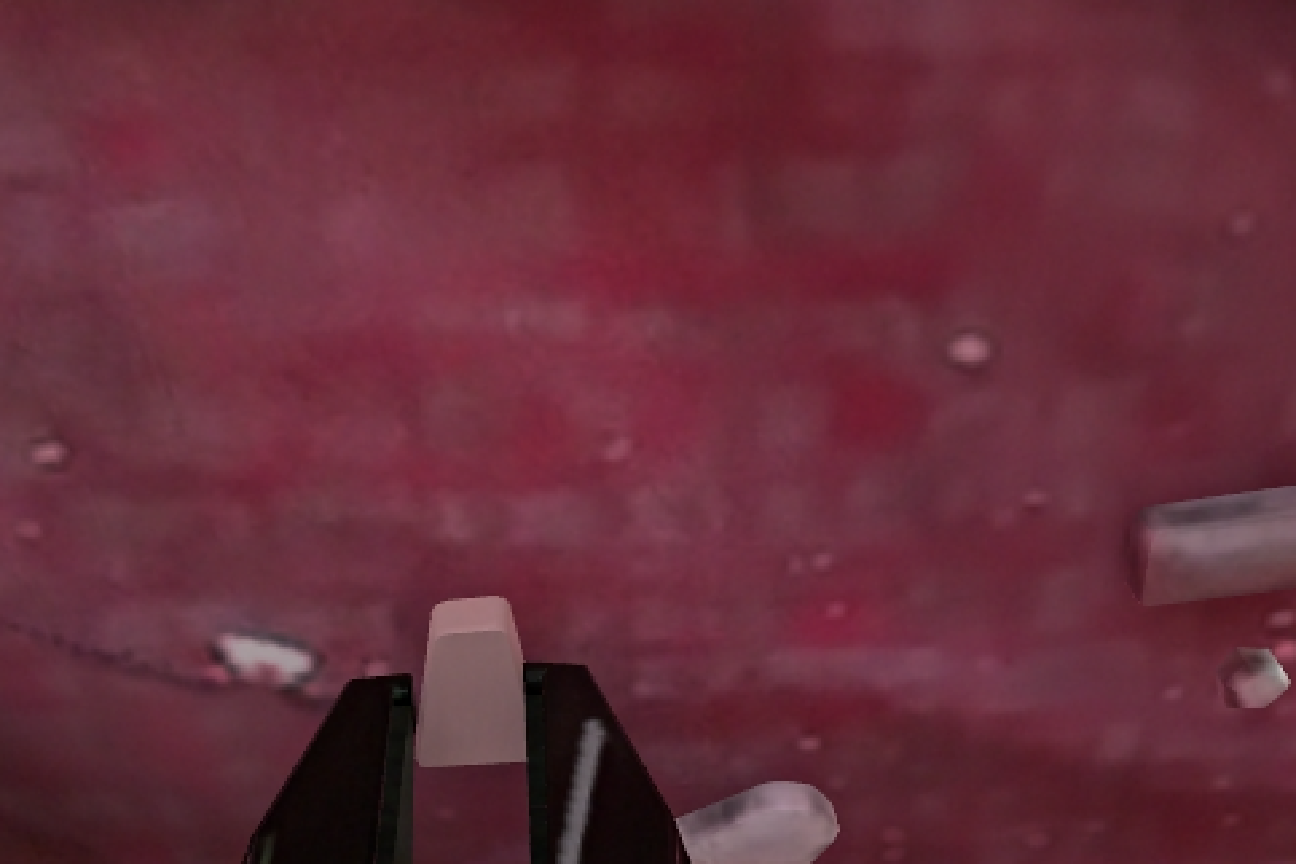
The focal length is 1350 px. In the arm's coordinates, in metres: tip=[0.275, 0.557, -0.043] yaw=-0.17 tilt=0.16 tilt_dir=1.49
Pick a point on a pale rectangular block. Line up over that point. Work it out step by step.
Pale rectangular block: at (1294, 546)
Going straight down, the gripper lands at: (481, 579)
Error right in the picture ~ 0.066 m
Error up in the picture ~ 0.007 m
Picture right, in the arm's axes = (cos(yaw), sin(yaw)) = (cos(-0.17), sin(-0.17)) = (0.986, -0.169)
Picture up, in the arm's axes = (-sin(yaw), cos(yaw)) = (0.169, 0.986)
Move = error right * picture right + error up * picture up = 0.066 * (0.986, -0.169) + 0.007 * (0.169, 0.986) = (0.066, -0.004) m
New position = tip + move = (0.275, 0.557) + (0.066, -0.004) = (0.341, 0.553) m
Distance to move = sqrt(0.066**2 + (-0.004)**2) = 0.066 m
Lined up to begin with (within 0.02 m)? 0.066 >= 0.02, so no
